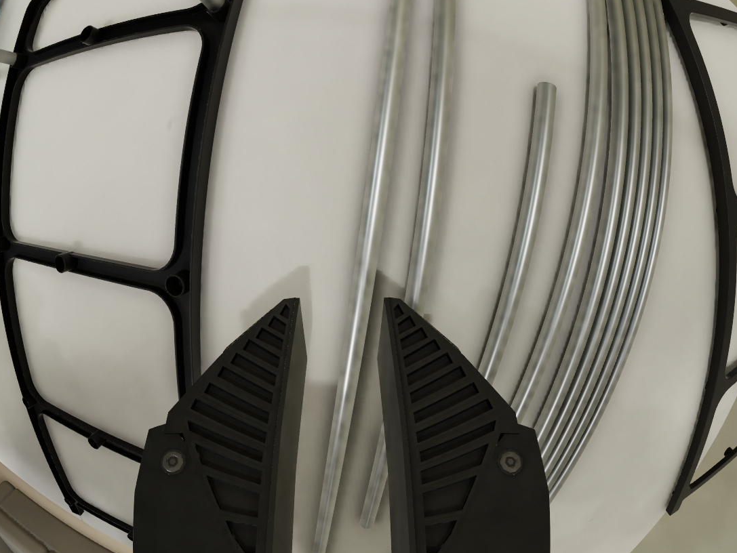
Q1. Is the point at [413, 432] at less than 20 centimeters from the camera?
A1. yes

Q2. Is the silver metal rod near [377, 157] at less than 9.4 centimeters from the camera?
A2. no

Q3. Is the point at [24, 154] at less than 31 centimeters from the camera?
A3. yes

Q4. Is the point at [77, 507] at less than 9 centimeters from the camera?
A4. no

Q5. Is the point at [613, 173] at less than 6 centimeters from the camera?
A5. no

